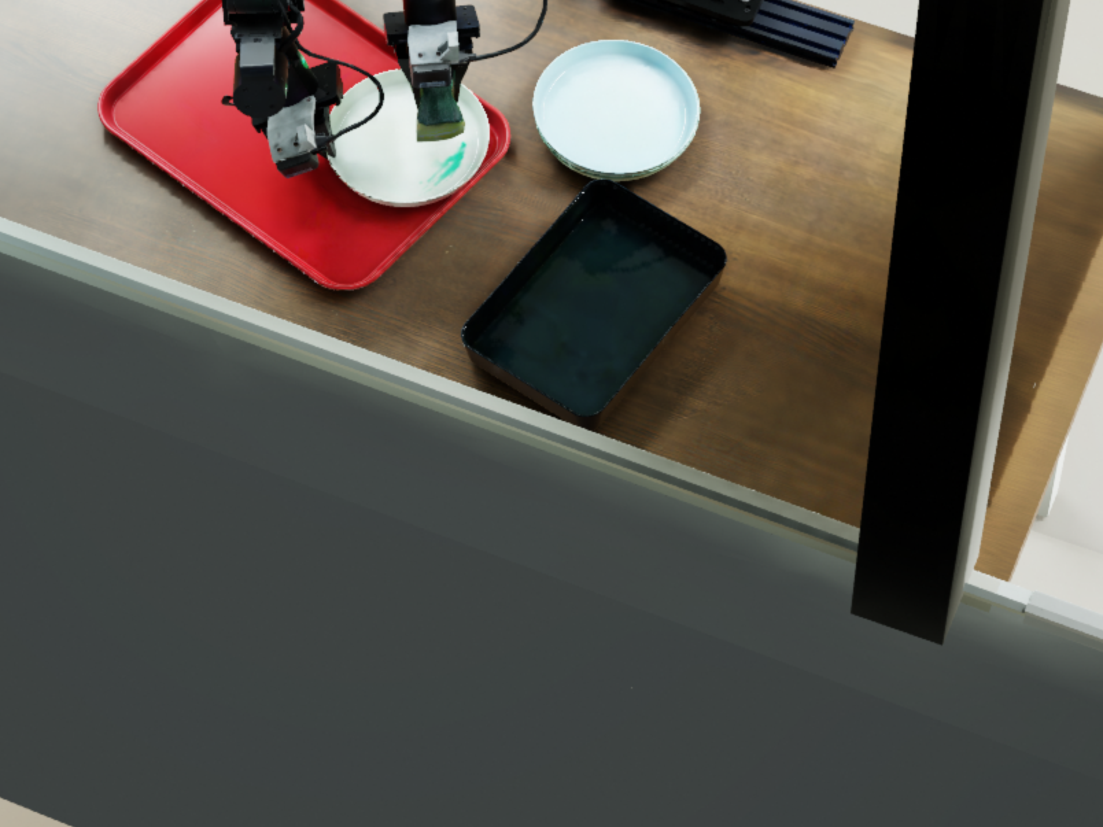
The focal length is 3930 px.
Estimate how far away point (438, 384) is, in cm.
379.8
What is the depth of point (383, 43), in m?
4.45
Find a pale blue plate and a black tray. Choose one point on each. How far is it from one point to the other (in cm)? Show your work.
Pale blue plate: at (600, 132), depth ≈ 436.9 cm
Black tray: at (604, 303), depth ≈ 425.3 cm
Difference across the image ≈ 19.2 cm
Depth difference = 436.9 - 425.3 = 11.6 cm
Total distance = √(difference across the image² + depth difference²) = √(19.2² + 11.6²) = 22.4 cm
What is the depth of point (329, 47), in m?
4.46
